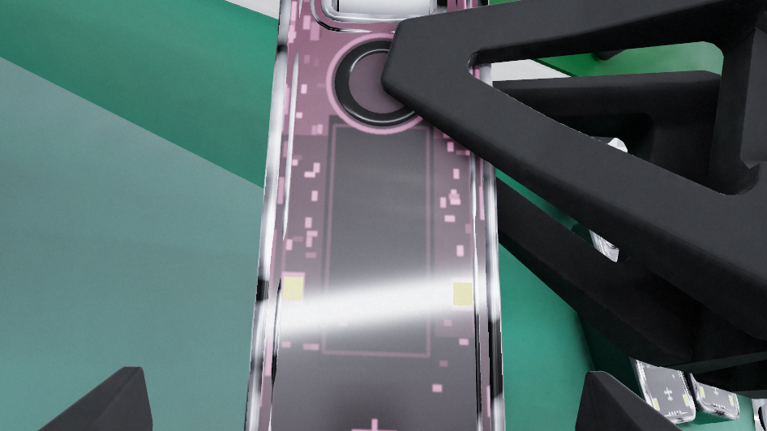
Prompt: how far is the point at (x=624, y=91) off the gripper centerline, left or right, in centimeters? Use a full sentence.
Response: The off-center distance of the point at (x=624, y=91) from the gripper centerline is 6.0 centimeters right.

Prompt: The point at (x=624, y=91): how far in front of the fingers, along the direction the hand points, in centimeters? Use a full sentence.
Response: Along where the gripper points, the separation between its tips and the point at (x=624, y=91) is 6.8 centimeters.

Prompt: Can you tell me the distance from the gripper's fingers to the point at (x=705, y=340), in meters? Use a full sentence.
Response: The gap from the gripper tips to the point at (x=705, y=340) is around 0.073 meters.

